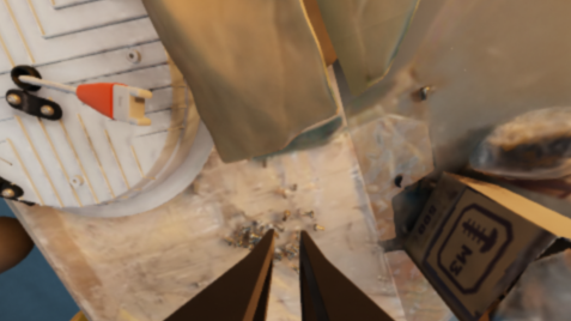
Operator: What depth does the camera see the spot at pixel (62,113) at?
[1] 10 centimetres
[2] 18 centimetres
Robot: 1
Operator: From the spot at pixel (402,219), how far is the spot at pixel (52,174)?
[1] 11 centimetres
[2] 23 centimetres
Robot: 2
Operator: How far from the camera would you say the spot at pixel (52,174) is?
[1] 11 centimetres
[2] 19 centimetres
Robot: 1
